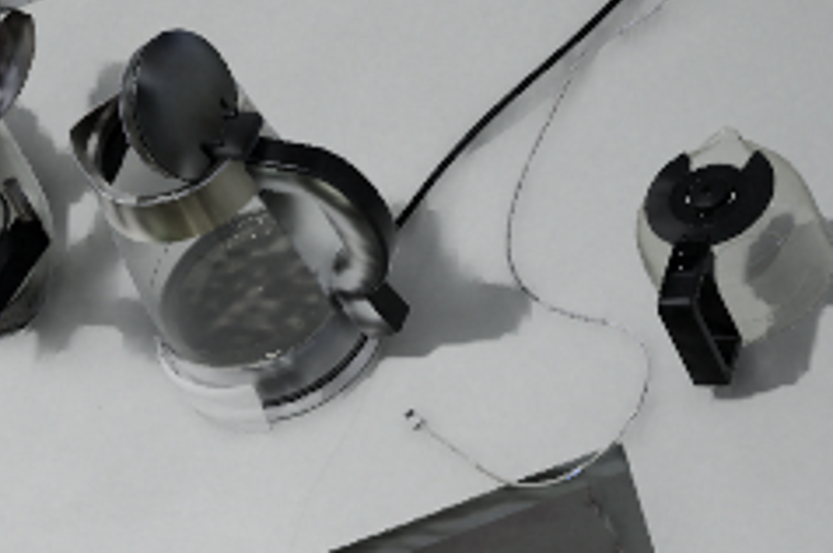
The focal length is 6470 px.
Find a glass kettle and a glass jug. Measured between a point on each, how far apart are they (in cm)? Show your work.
Glass kettle: pixel (215, 201), depth ≈ 443.2 cm
Glass jug: pixel (722, 295), depth ≈ 439.8 cm
Difference across the image ≈ 35.0 cm
Depth difference = 443.2 − 439.8 = 3.4 cm
Distance = √(difference across the image² + depth difference²) = √(35.0² + 3.4²) = 35.2 cm
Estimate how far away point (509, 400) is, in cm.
449.6
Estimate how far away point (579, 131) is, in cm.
463.8
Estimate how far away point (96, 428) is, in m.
4.639
